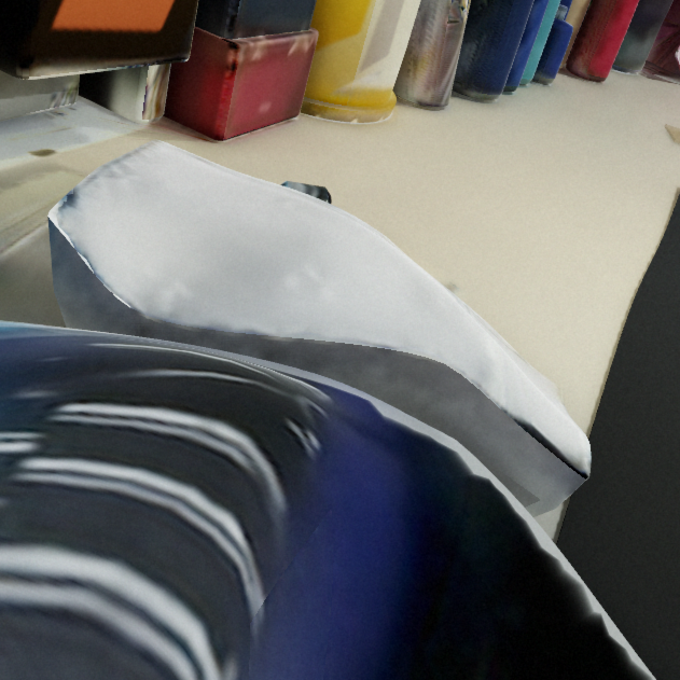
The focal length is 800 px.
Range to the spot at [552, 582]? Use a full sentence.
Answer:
Looking through the camera, the spot at [552, 582] is about 18.7 centimetres away.
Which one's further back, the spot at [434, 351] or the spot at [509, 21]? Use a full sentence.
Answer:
Of the pair the spot at [434, 351] and the spot at [509, 21], the one farther out is the spot at [509, 21].
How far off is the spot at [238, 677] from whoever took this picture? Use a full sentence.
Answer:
From the look of it, the spot at [238, 677] is 11.1 centimetres from the camera.
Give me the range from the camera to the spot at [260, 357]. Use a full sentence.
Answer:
Seen from the camera, the spot at [260, 357] lies at a depth of 21.8 centimetres.
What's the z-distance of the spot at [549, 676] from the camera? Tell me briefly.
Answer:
The depth of the spot at [549, 676] is 17.2 centimetres.
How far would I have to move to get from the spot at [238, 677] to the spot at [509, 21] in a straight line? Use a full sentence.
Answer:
The distance of the spot at [238, 677] from the spot at [509, 21] is about 58.3 centimetres.
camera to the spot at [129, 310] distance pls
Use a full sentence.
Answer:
Measured from the camera, the spot at [129, 310] is 20.8 centimetres away.
